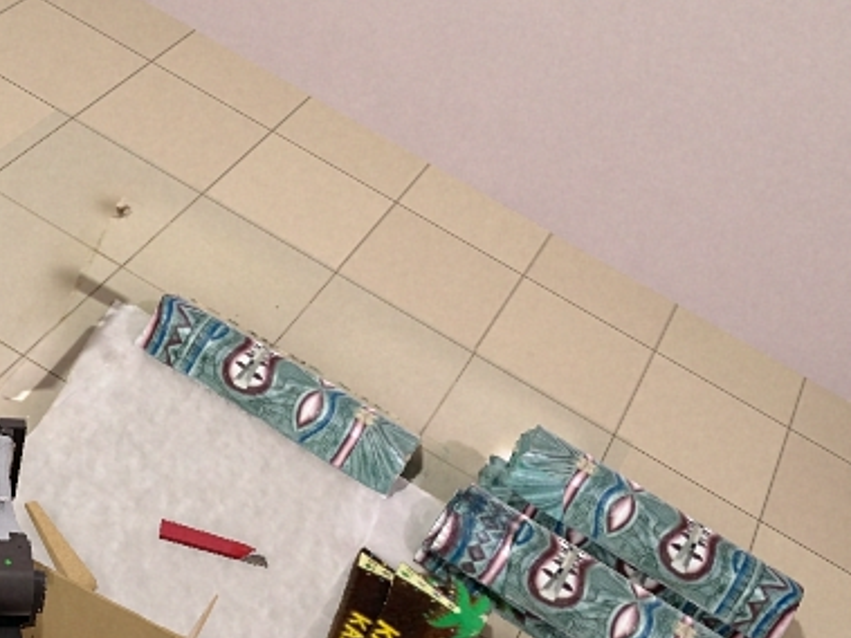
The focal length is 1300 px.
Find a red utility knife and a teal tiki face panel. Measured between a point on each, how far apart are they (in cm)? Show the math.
Red utility knife: at (196, 540), depth ≈ 194.9 cm
Teal tiki face panel: at (580, 598), depth ≈ 199.0 cm
Difference across the image ≈ 59.3 cm
Depth difference = 199.0 - 194.9 = 4.1 cm
Total distance = √(difference across the image² + depth difference²) = √(59.3² + 4.1²) = 59.4 cm
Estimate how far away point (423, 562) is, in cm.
205.7
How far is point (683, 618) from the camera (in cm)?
200.9
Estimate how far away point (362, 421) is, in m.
2.142
